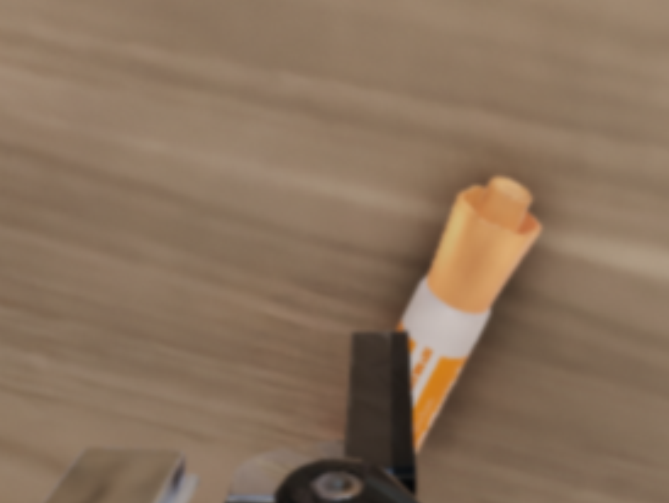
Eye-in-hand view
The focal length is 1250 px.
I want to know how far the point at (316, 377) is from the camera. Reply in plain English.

About 306 millimetres.

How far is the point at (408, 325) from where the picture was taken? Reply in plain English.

It's 281 millimetres away.

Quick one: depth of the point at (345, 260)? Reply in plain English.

Estimated at 290 millimetres.

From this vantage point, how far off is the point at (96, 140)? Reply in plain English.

I'd estimate 281 millimetres.

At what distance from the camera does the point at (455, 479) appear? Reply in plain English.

Approximately 317 millimetres.

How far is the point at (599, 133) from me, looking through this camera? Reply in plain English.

Depth: 270 millimetres.

